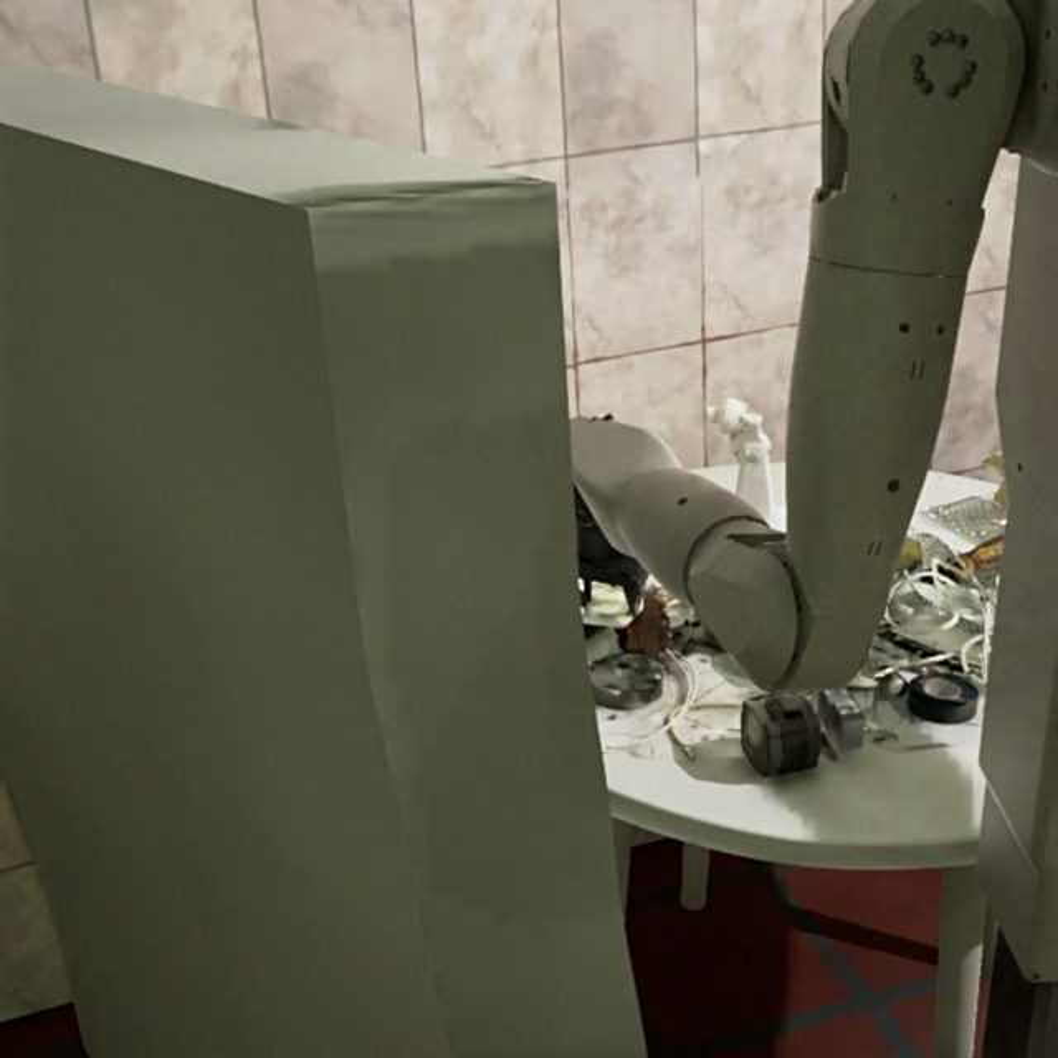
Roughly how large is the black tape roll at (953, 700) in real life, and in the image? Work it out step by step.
True size ≈ 7.6 cm
Edges: (907, 693), (978, 703)
Size in the image = √((978 − 907)² + (703 − 693)²) = 72 px
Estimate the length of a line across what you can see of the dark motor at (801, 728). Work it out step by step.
True size ≈ 13.2 cm
Edges: (740, 741), (864, 716)
Size in the image = √((864 − 740)² + (741 − 716)²) = 126 px
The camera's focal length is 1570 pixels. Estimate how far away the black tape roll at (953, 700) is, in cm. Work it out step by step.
Distance from the camera = focal length × true size / size in the image = 1570 × 7.6 / 72 = 165.7 cm
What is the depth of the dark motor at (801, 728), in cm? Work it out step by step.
Distance from the camera = focal length × true size / size in the image = 1570 × 13.2 / 126 = 164.5 cm
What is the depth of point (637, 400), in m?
2.36
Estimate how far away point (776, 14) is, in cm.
221.0
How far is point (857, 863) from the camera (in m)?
1.54
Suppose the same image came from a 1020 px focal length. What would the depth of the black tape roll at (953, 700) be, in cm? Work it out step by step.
Distance from the camera = focal length × true size / size in the image = 1020 × 7.6 / 72 = 107.7 cm
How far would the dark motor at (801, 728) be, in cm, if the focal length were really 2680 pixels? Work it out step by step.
Distance from the camera = focal length × true size / size in the image = 2680 × 13.2 / 126 = 280.8 cm
